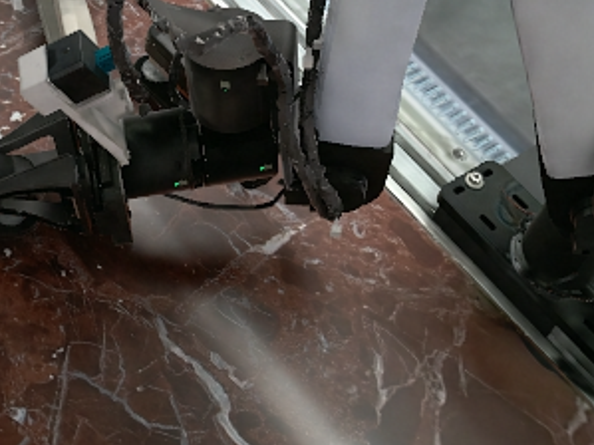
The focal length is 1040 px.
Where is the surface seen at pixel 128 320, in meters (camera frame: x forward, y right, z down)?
(0.721, -0.117, 0.068)

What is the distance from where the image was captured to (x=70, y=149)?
2.346 ft

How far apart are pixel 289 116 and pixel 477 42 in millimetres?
395

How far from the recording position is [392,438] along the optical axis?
717 millimetres

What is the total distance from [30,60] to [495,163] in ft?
1.311

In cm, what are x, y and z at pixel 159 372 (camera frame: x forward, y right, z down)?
(70.3, -9.2, 10.0)

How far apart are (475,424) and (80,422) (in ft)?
0.894

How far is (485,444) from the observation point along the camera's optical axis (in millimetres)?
731

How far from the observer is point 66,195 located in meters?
0.675

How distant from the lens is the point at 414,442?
71.9cm

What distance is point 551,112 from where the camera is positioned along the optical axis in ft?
2.118

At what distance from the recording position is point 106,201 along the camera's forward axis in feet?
2.173

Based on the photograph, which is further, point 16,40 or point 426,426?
point 16,40

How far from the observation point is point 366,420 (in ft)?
2.362

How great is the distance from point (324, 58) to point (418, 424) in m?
0.265

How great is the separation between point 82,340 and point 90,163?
120 millimetres

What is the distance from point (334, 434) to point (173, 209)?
208mm

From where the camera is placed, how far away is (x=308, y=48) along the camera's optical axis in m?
0.633

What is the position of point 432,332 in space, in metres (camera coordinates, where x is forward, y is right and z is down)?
(0.776, 0.100, 0.081)
